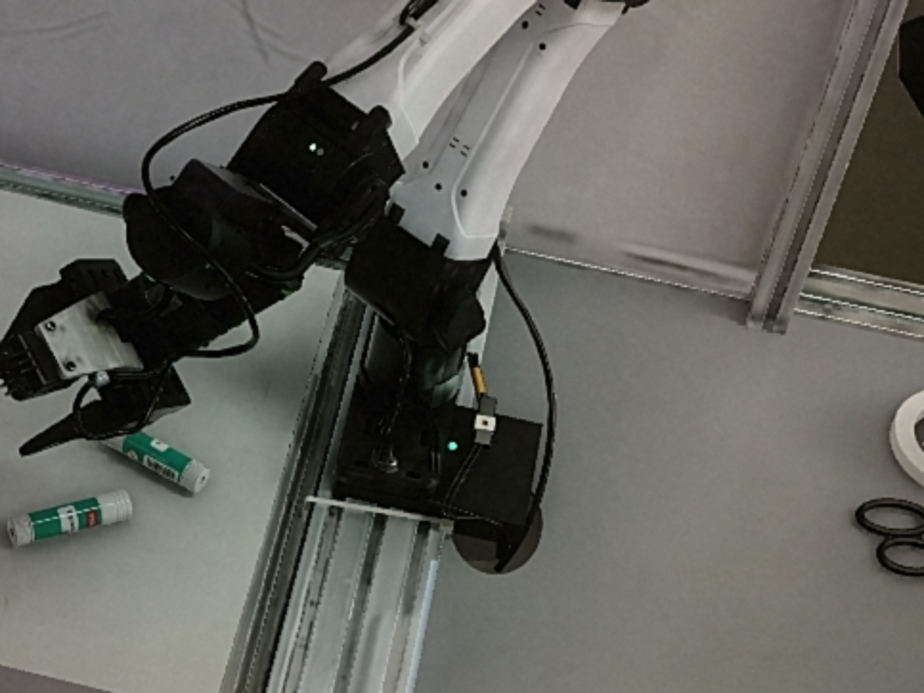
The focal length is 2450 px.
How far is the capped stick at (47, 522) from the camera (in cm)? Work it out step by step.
Real size ≈ 6.4 cm
Edge pixels: (9, 532), (103, 509)
Size in pixels = √((103 − 9)² + (532 − 509)²) = 97 px
Depth = focal length × real size ÷ size in pixels = 2450 × 6.4 ÷ 97 = 161.6 cm
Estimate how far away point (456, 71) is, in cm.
145.3
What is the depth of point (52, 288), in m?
1.475
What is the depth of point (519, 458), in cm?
168.7
